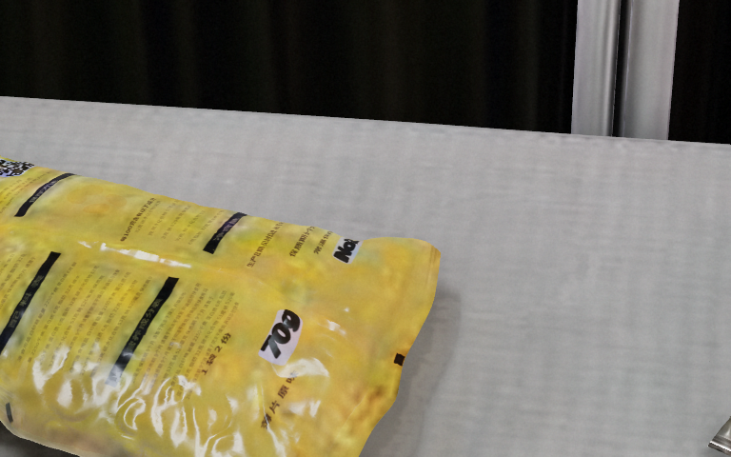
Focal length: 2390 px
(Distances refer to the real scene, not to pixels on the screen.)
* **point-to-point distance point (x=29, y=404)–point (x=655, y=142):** 35.7 centimeters
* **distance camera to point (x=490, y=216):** 110.8 centimeters
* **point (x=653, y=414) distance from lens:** 99.6 centimeters
